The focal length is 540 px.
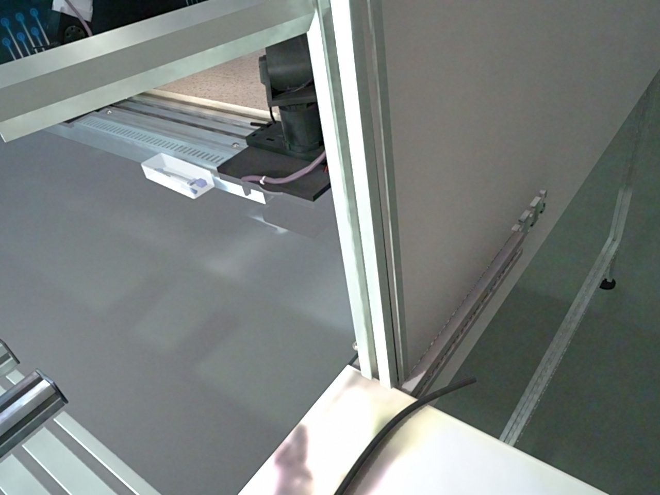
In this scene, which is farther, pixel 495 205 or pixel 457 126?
pixel 495 205

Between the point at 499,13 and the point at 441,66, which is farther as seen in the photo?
the point at 499,13

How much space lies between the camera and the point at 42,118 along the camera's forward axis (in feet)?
0.730

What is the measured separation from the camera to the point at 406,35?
311mm

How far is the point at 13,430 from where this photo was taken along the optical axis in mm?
454

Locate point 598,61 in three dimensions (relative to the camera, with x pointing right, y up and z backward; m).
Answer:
(0.338, 0.234, -0.676)

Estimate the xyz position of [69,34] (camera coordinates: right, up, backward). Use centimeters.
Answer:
(-49.6, 40.5, -102.3)

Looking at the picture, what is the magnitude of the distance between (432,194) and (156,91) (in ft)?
2.869

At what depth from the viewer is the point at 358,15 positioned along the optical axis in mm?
266

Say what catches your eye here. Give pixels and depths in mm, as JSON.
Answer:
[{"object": "cable", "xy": [392, 426], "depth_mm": 410}]

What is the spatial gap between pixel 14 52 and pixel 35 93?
4.250 feet

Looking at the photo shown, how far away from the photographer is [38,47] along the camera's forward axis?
1.026m

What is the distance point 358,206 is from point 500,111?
20.0 cm

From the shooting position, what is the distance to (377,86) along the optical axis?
0.299 m

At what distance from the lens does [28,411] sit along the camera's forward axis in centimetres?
45.1

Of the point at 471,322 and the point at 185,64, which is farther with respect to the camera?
the point at 471,322

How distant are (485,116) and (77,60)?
12.54 inches

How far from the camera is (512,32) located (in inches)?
17.04
